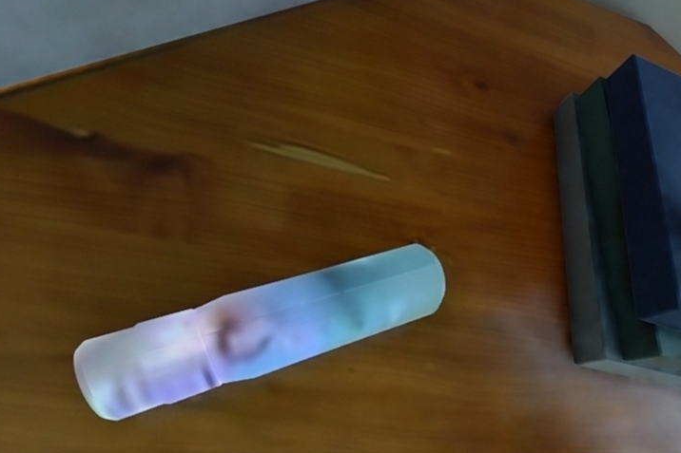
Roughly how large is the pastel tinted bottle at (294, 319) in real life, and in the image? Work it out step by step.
Real size ≈ 15.8 cm
Edge pixels: (80, 386), (443, 273)
Apparent size = √((443 − 80)² + (386 − 273)²) = 380 px
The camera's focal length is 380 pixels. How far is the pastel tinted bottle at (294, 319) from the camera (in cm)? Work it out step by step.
Depth = focal length × real size ÷ apparent size = 380 × 15.8 ÷ 380 = 15.8 cm
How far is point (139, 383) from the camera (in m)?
0.144
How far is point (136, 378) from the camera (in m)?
0.144
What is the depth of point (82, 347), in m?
0.144
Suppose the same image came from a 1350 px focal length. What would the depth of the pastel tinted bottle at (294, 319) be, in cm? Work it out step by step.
Depth = focal length × real size ÷ apparent size = 1350 × 15.8 ÷ 380 = 56.1 cm
